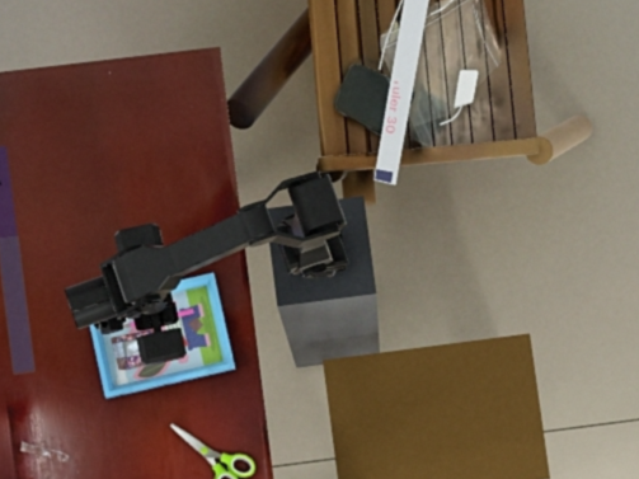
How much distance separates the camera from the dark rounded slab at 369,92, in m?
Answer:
4.42m.
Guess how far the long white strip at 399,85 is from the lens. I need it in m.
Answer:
4.42m.
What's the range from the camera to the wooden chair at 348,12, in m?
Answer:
4.46m.
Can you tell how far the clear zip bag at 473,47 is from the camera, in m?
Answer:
4.44m.
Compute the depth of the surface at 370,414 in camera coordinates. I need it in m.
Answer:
4.41m.
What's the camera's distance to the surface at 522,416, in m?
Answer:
4.40m.
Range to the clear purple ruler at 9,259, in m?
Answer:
4.05m.
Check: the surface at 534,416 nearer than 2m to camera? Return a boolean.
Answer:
False
